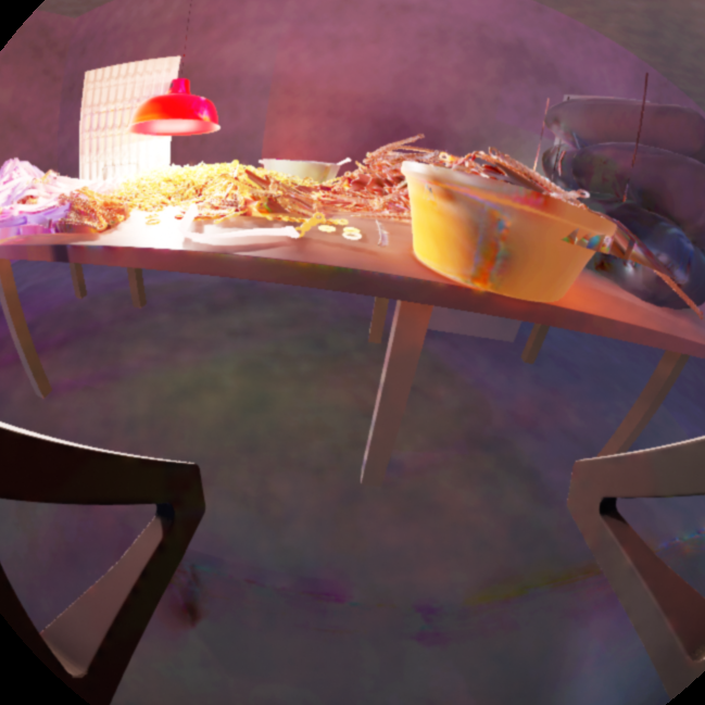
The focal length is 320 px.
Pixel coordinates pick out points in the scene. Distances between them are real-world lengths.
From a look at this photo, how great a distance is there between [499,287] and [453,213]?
0.098 meters

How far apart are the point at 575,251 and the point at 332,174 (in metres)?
1.011

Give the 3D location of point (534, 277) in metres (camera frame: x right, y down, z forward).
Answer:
(0.201, -0.081, 0.312)

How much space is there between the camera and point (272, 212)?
559mm

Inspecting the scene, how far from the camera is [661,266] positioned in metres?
0.333

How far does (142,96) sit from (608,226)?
125.4cm

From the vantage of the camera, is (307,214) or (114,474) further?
(307,214)

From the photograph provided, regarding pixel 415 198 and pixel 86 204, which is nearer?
pixel 415 198

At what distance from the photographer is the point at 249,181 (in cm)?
57.0

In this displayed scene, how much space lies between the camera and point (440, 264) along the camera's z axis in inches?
14.41

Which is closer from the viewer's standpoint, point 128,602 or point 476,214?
point 128,602

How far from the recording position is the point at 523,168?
0.380 meters

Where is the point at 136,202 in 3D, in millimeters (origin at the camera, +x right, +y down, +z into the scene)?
(-512, -335, 583)

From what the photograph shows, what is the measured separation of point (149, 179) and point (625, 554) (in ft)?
3.183

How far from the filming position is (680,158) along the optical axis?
347 mm

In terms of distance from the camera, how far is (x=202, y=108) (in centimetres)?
60.1

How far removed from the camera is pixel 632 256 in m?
0.332
